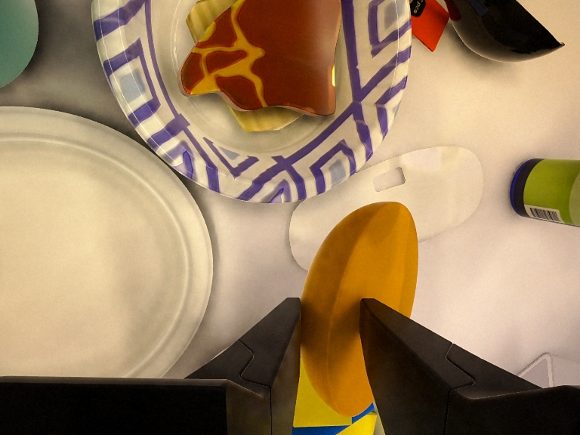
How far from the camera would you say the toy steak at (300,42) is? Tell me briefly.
Seen from the camera, the toy steak at (300,42) lies at a depth of 0.177 m.
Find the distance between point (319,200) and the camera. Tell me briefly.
Measured from the camera, point (319,200) is 0.223 m away.
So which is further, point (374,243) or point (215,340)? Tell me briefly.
Comparing how far point (374,243) and point (215,340) are from the camera, the farther is point (215,340).
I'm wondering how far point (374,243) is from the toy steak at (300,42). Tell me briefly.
From the toy steak at (300,42) to point (374,243) it is 0.120 m.
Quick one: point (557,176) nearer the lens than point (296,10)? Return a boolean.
false
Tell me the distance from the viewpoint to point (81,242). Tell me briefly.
Measured from the camera, point (81,242) is 0.174 m away.
